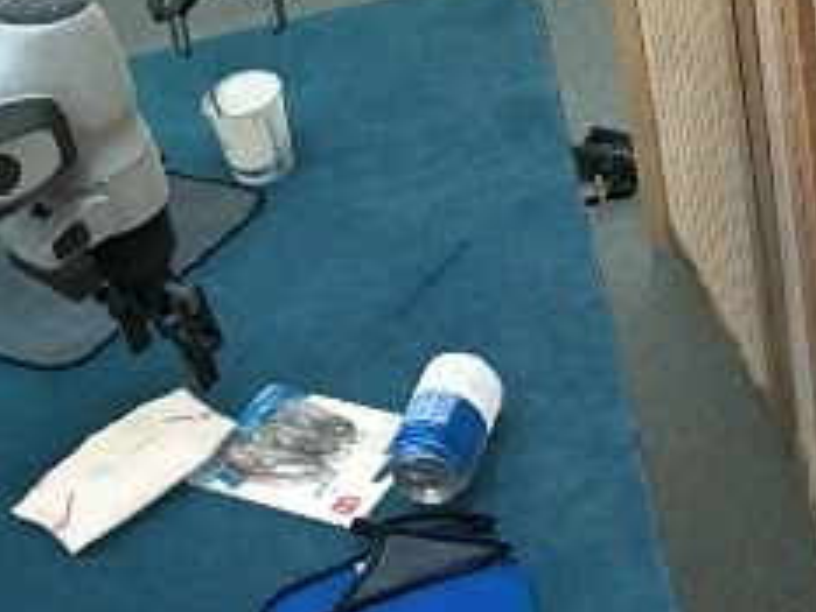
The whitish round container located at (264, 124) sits 1.86 m from the camera.
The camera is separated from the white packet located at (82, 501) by 1.56 m.
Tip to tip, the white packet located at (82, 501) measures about 0.17 m.
